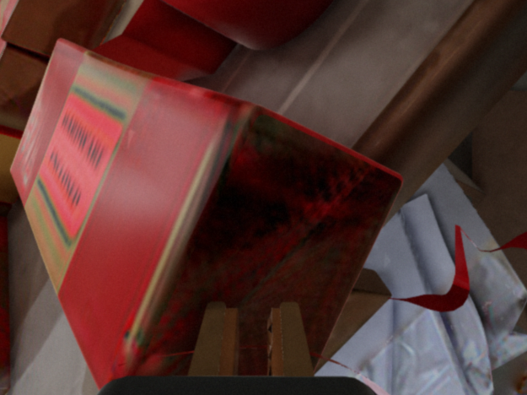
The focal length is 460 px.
Give me the in-plane correction for aiming the gripper at the surface at (x=33, y=8). (Unit: inches) Roughly is fine. Format: JSON Positive means right and down. -> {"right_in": -7, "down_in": -2}
Along the line the hand is pointing, how far ahead of the fingertips does the surface at (x=33, y=8) lie? (Unit: inches) Roughly is fine. Format: JSON -> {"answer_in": 11}
Test item: indicate whether the surface at (x=341, y=78) is located left or right of the gripper. Format: JSON -> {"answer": "right"}
Are the gripper fingertips closer than 10 inches to the surface at (x=454, y=18)? Format: JSON -> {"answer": true}
How deep is the surface at (x=341, y=78) relative to the fingertips, in the gripper's pointing direction? (Unit: inches) Roughly is fine. Format: JSON -> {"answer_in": 3}
